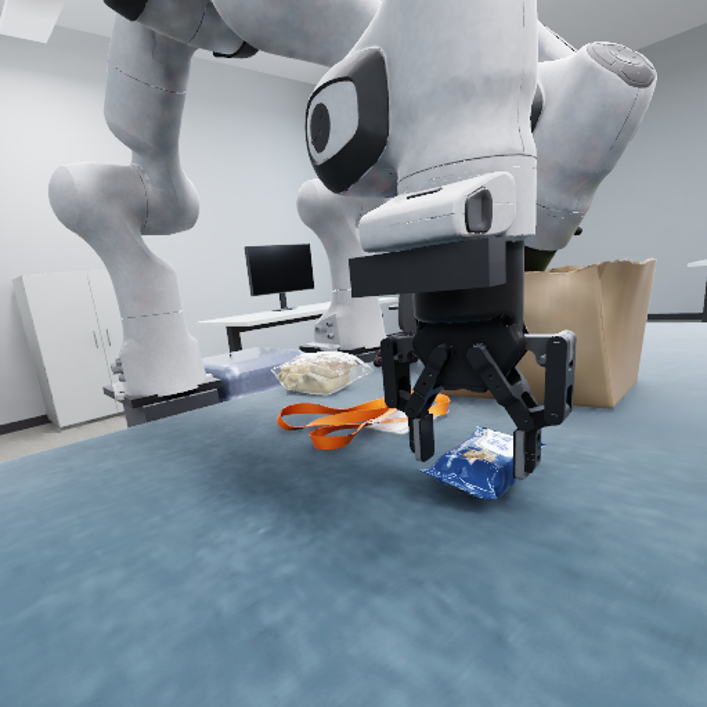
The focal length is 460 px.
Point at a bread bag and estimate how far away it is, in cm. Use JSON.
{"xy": [341, 372], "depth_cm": 68.3}
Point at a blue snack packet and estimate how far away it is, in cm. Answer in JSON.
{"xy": [476, 454], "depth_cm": 35.3}
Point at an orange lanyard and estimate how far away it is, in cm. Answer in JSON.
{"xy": [364, 414], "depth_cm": 56.7}
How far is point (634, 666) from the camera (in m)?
0.20
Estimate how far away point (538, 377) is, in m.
0.55
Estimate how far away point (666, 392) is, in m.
0.55
